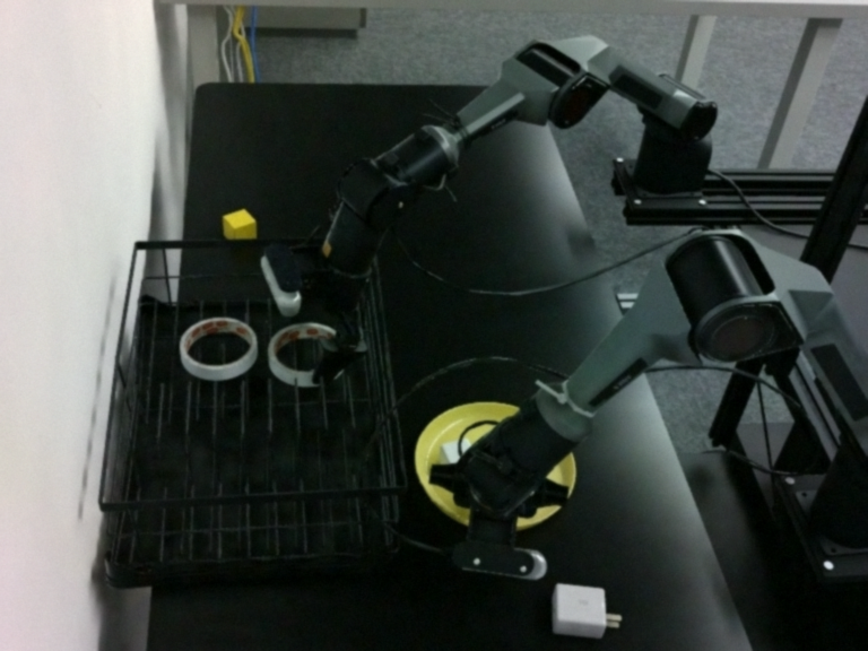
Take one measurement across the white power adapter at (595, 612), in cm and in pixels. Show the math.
Physical size ≈ 6.9 cm
Edge pixels: (552, 608), (620, 615)
Size in the image = √((620 - 552)² + (615 - 608)²) = 68 px
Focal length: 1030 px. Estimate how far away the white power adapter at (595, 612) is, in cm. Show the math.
Distance = focal length · physical size / size in the image = 1030 · 6.9 / 68 = 104.5 cm
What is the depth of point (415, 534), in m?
1.118
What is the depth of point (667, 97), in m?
1.326
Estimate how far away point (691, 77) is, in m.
2.830
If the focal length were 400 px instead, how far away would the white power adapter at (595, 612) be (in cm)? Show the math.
Distance = focal length · physical size / size in the image = 400 · 6.9 / 68 = 40.6 cm
